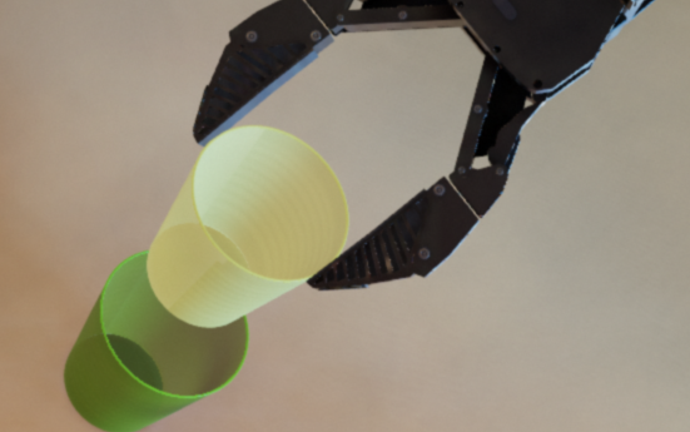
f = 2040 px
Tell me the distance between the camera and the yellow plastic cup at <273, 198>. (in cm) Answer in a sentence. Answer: It's 95.2 cm away.
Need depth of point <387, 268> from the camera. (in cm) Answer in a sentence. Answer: It's 87.6 cm away.
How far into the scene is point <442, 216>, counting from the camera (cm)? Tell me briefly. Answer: About 87.6 cm.
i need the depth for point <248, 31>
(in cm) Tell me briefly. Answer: About 88.4 cm.
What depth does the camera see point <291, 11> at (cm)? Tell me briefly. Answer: Depth: 88.3 cm.
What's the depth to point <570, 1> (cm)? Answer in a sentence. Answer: It's roughly 86.1 cm from the lens.
